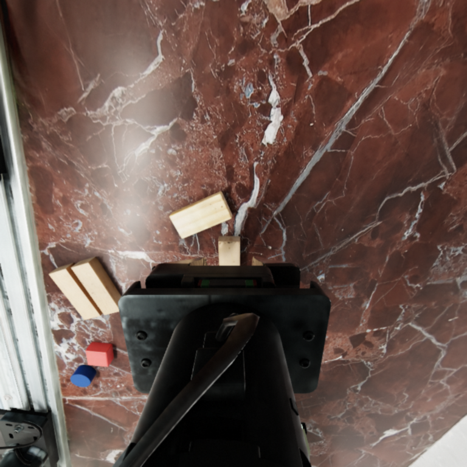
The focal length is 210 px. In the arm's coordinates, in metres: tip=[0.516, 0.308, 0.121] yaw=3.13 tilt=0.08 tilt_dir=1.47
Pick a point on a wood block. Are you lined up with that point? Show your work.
Wood block: pixel (229, 249)
Going straight down, the gripper lands at: (229, 250)
Offset right in the image: about 0.000 m
Offset up in the image: about 0.002 m
Image right, in the arm's axes = (cos(yaw), sin(yaw)) = (cos(3.13), sin(3.13)) = (-1.000, 0.012)
Image up, in the arm's axes = (-sin(yaw), cos(yaw)) = (-0.012, -1.000)
Move = offset right * image right + offset up * image up = 0.000 * (-1.000, 0.012) + 0.002 * (-0.012, -1.000) = (0.000, -0.002) m
Goal = tip + move = (0.516, 0.308) + (0.000, -0.002) = (0.516, 0.306) m
Length of the move = sqrt(0.000^2 + (-0.002)^2) = 0.002 m
Lined up (within 0.02 m)? 0.002 < 0.02, so yes
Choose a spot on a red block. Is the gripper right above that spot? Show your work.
Red block: pixel (93, 352)
Going straight down, the gripper lands at: (229, 250)
Offset right in the image: about -0.192 m
Offset up in the image: about -0.162 m
Image right, in the arm's axes = (cos(yaw), sin(yaw)) = (cos(3.13), sin(3.13)) = (-1.000, 0.012)
Image up, in the arm's axes = (-sin(yaw), cos(yaw)) = (-0.012, -1.000)
Move = offset right * image right + offset up * image up = -0.192 * (-1.000, 0.012) + (-0.162) * (-0.012, -1.000) = (0.194, 0.160) m
Goal = tip + move = (0.516, 0.308) + (0.194, 0.160) = (0.710, 0.468) m
Length of the move = sqrt(0.194^2 + 0.160^2) = 0.251 m
Lined up (within 0.02 m)? 0.251 >= 0.02, so no
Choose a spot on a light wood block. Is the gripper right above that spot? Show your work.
Light wood block: pixel (185, 226)
Going straight down, the gripper lands at: (229, 250)
Offset right in the image: about -0.046 m
Offset up in the image: about 0.028 m
Image right, in the arm's axes = (cos(yaw), sin(yaw)) = (cos(3.13), sin(3.13)) = (-1.000, 0.012)
Image up, in the arm's axes = (-sin(yaw), cos(yaw)) = (-0.012, -1.000)
Move = offset right * image right + offset up * image up = -0.046 * (-1.000, 0.012) + 0.028 * (-0.012, -1.000) = (0.046, -0.029) m
Goal = tip + move = (0.516, 0.308) + (0.046, -0.029) = (0.562, 0.279) m
Length of the move = sqrt(0.046^2 + (-0.029)^2) = 0.054 m
Lined up (within 0.02 m)? 0.054 >= 0.02, so no
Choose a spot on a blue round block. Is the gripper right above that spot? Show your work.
Blue round block: pixel (83, 373)
Going straight down, the gripper lands at: (229, 250)
Offset right in the image: about -0.223 m
Offset up in the image: about -0.211 m
Image right, in the arm's axes = (cos(yaw), sin(yaw)) = (cos(3.13), sin(3.13)) = (-1.000, 0.012)
Image up, in the arm's axes = (-sin(yaw), cos(yaw)) = (-0.012, -1.000)
Move = offset right * image right + offset up * image up = -0.223 * (-1.000, 0.012) + (-0.211) * (-0.012, -1.000) = (0.226, 0.208) m
Goal = tip + move = (0.516, 0.308) + (0.226, 0.208) = (0.742, 0.516) m
Length of the move = sqrt(0.226^2 + 0.208^2) = 0.307 m
Lined up (within 0.02 m)? 0.307 >= 0.02, so no
